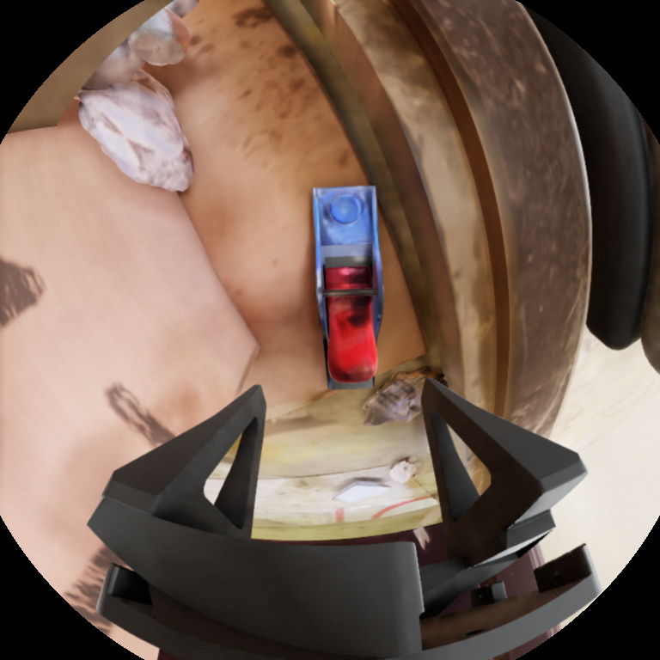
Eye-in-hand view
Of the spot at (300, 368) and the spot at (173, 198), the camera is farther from the spot at (300, 368).
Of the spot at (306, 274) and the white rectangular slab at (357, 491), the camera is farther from the white rectangular slab at (357, 491).
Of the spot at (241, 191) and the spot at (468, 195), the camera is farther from the spot at (241, 191).
